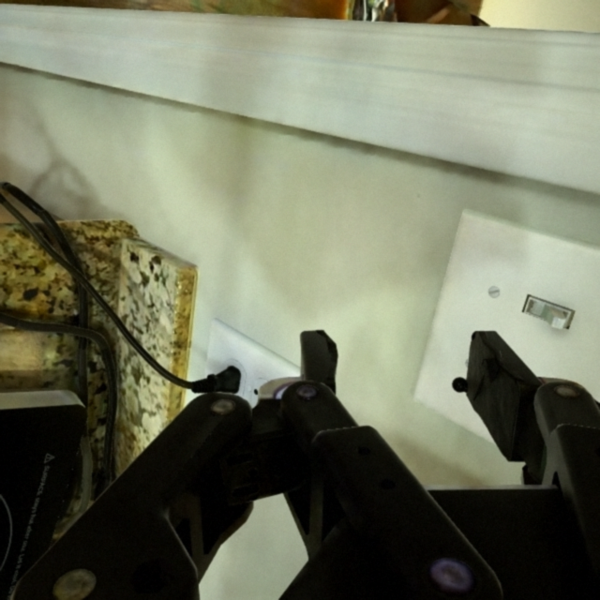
Operator: Give the depth of the black power cord at pixel <14, 213> relative to the camera. Answer in millimeters. Digits only.
Robot: 457
Operator: what is distance of the wall fixture at pixel <550, 315> to the camera
Answer in millimeters. Digits only.
Robot: 272
Operator: If I drew a straight line from the spot at <278, 320> to the spot at <460, 332>, how long would it be (millimeters)? Digits only.
Robot: 160
Operator: What is the direct line distance between the black power cord at pixel <14, 213> and the wall fixture at pixel <550, 315> (millimeters)? Digits only.
Robot: 421
Operator: What distance is there between the spot at <236, 569> and the spot at <398, 512> (millimeters)? Digits only.
Robot: 508
